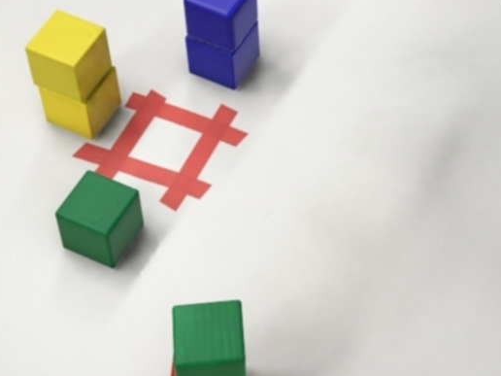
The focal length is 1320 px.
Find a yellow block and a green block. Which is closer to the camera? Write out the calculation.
Yellow block: at (75, 113), depth ≈ 114.7 cm
Green block: at (215, 360), depth ≈ 92.3 cm
Comparison: 92.3 < 114.7
Closer: green block
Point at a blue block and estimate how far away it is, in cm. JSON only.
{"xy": [223, 10], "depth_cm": 114.5}
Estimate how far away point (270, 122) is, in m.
1.192
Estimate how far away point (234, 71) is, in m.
1.195
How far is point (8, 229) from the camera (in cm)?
110.3
